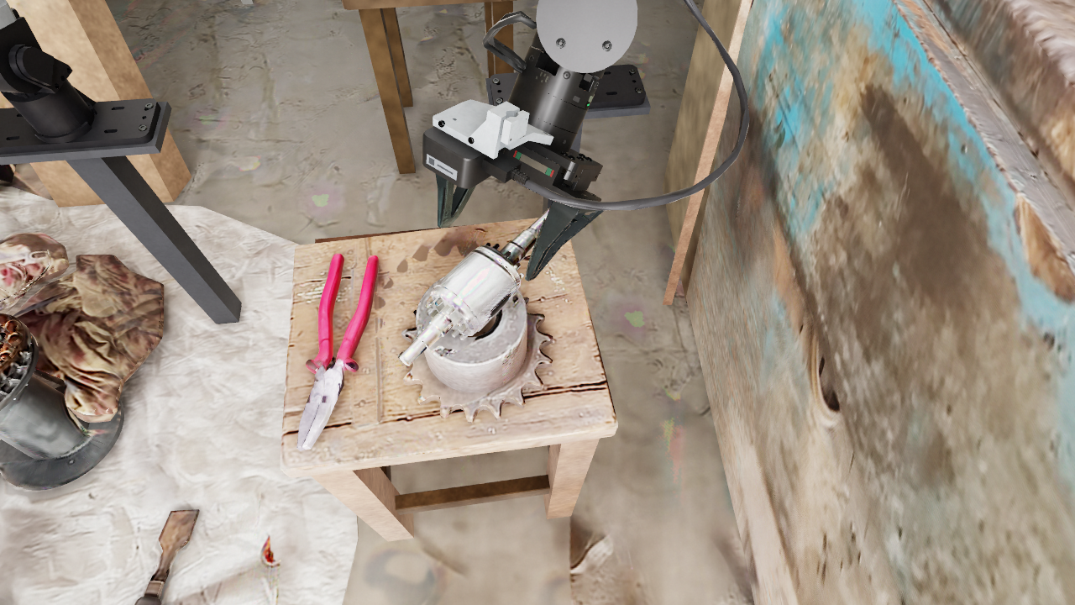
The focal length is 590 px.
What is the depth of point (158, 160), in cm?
123.6
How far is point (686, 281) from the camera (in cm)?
115.0
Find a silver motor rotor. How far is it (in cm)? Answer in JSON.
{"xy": [471, 291], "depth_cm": 48.0}
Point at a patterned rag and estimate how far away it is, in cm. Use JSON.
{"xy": [81, 349], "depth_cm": 97.8}
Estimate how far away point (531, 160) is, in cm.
41.5
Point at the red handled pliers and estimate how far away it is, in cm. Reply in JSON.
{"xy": [325, 379], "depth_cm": 55.5}
